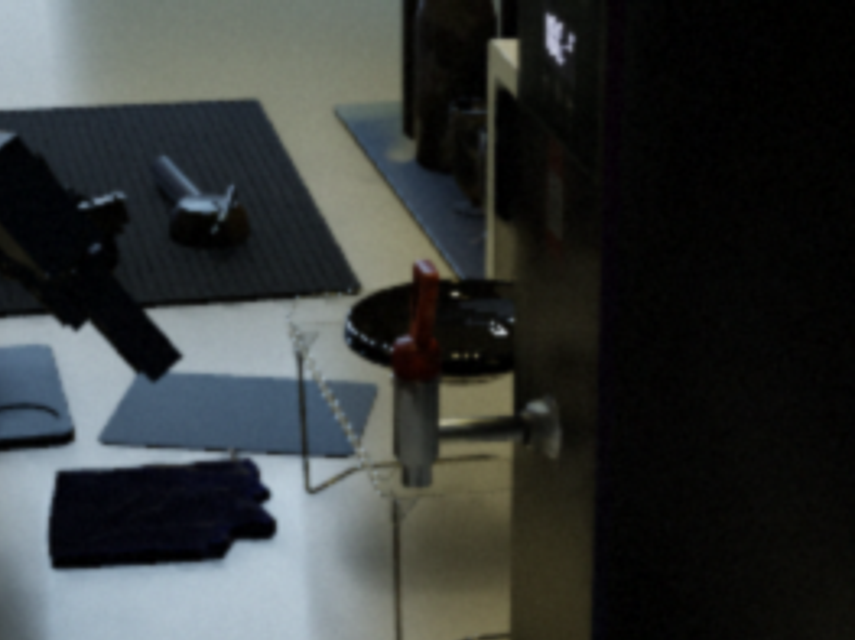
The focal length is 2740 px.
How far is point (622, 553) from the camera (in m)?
1.484
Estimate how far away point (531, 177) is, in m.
1.532
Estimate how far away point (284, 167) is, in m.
2.718
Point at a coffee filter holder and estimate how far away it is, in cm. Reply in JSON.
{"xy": [216, 216], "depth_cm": 248.7}
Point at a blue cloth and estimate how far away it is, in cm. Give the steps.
Location: (170, 527)
Opposite edges: (49, 526), (269, 499)
Apparent size = √((269 - 49)² + (526 - 499)²) = 222 px
True size ≈ 16.2 cm
Depth = focal length · true size / apparent size = 2740 · 16.2 / 222 = 199.9 cm
